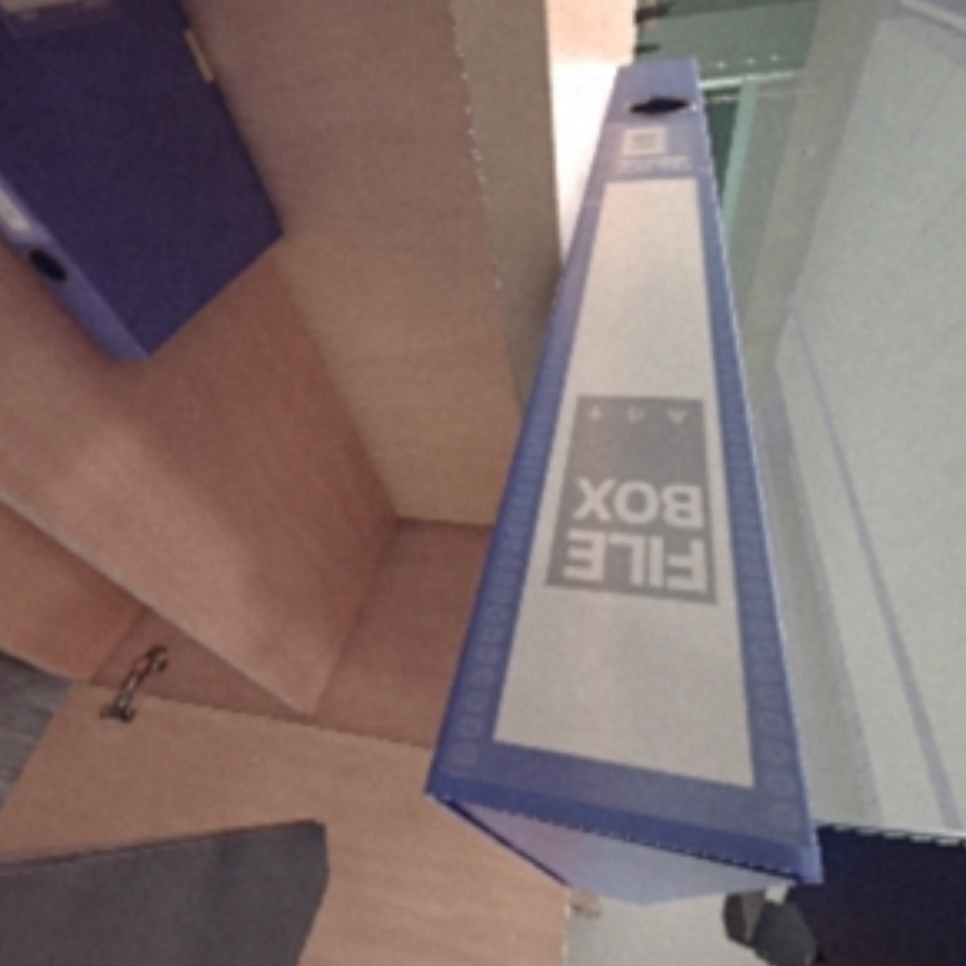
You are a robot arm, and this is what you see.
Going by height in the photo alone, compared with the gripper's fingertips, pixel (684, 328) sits higher.
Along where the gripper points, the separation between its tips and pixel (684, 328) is 0.032m.
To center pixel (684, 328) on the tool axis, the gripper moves 0.026m to the right and 0.084m up.
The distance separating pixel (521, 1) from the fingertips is 0.145m.
